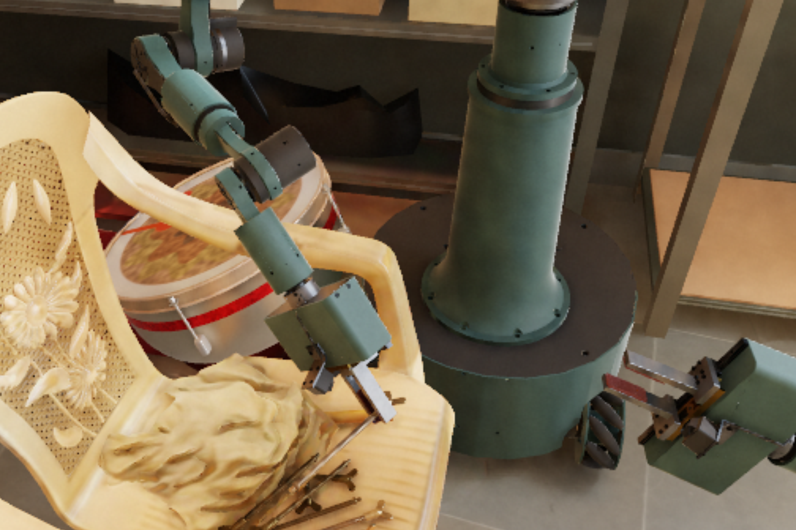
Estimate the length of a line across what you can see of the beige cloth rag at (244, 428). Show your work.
Actual span ≈ 22.8 cm
Edge pixels: (159, 499), (298, 385)
Apparent span = √((298 - 159)² + (499 - 385)²) = 180 px
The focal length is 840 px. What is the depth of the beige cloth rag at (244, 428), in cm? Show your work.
Depth = focal length · actual span / apparent span = 840 · 22.8 / 180 = 106.4 cm
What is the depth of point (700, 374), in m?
0.76
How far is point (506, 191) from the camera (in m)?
1.23
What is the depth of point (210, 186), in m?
1.73
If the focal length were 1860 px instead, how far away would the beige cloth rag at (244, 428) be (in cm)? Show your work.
Depth = focal length · actual span / apparent span = 1860 · 22.8 / 180 = 235.6 cm
